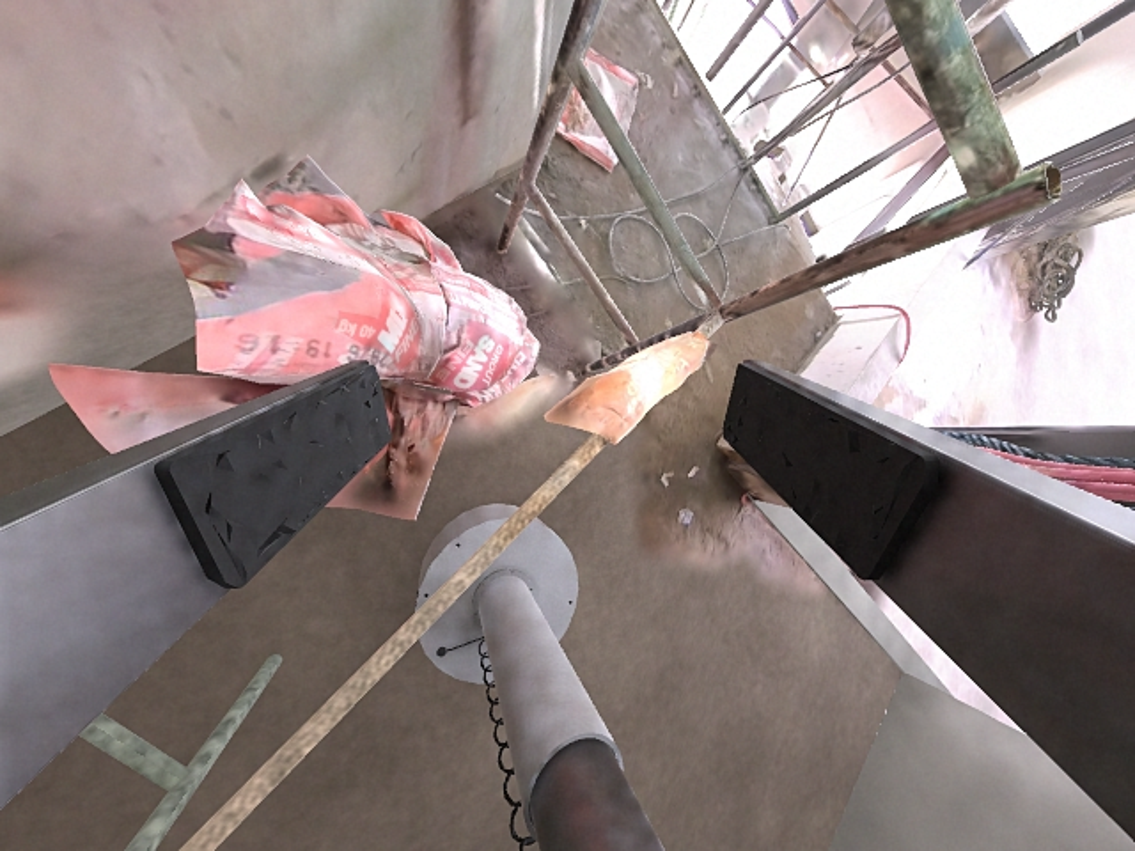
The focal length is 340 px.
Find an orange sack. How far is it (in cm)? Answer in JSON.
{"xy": [605, 410], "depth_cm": 64.2}
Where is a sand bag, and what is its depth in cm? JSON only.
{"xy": [476, 320], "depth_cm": 86.2}
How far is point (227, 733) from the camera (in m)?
0.81
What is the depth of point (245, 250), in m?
0.48
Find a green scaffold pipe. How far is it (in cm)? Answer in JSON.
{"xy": [995, 201], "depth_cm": 38.6}
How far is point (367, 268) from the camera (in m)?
0.61
